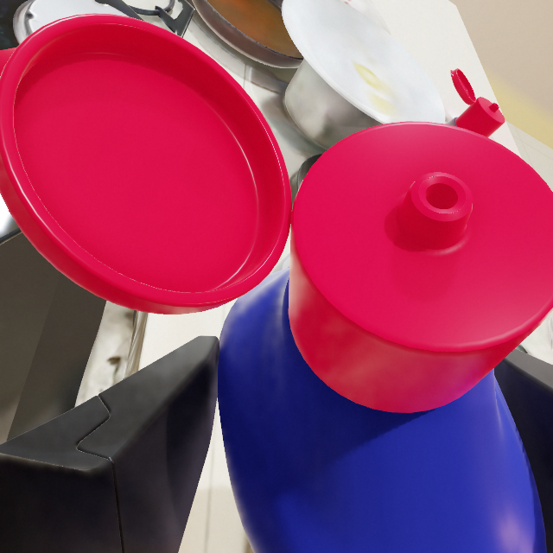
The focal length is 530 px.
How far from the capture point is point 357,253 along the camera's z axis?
0.05m

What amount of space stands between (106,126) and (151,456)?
0.04m

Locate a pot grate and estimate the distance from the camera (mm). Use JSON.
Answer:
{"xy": [180, 28], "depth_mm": 638}

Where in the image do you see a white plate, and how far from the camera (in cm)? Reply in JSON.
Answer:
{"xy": [371, 75], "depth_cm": 66.7}

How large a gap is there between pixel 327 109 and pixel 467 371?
62.9cm

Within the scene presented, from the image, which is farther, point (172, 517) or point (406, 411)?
point (172, 517)

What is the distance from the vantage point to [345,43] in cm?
67.8

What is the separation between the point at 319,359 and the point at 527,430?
0.05 m

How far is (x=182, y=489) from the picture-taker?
85 mm

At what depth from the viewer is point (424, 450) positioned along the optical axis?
0.06 m

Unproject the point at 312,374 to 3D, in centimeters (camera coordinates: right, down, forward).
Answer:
(0.4, 1.2, 6.3)

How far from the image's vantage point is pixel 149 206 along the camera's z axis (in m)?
0.05

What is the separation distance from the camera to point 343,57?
0.65m

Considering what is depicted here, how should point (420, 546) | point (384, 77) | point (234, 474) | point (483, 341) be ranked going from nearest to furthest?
point (483, 341) < point (420, 546) < point (234, 474) < point (384, 77)

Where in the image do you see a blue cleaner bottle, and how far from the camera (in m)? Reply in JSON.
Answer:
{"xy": [426, 448], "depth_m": 0.063}

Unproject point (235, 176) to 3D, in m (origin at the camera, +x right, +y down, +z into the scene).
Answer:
(-0.004, -0.010, 0.053)

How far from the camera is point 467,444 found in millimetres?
65

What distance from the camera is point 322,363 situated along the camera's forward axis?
5.7 centimetres

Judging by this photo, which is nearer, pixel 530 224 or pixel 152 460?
pixel 530 224

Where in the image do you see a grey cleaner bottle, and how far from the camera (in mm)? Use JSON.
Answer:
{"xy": [488, 119], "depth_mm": 338}

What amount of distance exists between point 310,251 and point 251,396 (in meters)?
0.04
